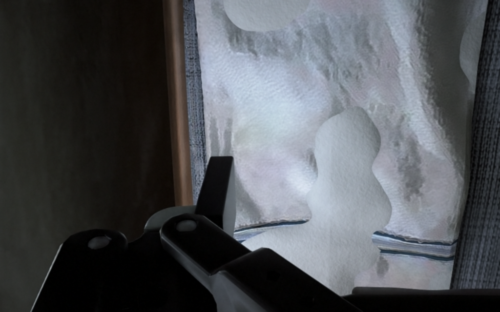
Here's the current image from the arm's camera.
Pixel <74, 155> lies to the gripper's left.
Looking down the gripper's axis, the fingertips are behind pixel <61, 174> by 6.3 inches.
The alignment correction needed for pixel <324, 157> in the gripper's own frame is 0.1 inches left and 2.2 inches down.
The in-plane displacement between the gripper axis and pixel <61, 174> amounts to 7.0 inches left and 3.4 inches down.
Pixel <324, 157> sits 5.7 inches from the gripper's fingertips.
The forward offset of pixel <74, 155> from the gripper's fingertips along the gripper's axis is 7.1 inches.
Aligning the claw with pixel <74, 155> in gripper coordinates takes 6.9 inches left and 3.2 inches down.
